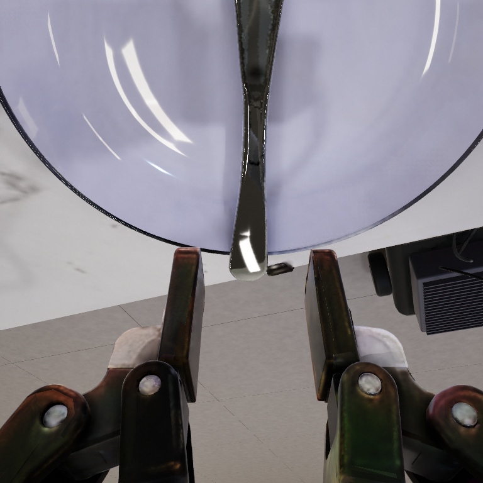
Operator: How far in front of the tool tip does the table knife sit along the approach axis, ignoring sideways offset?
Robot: 52 mm
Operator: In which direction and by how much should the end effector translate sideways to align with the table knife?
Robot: right by 2 mm
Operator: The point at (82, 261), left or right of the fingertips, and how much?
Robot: left by 109 mm
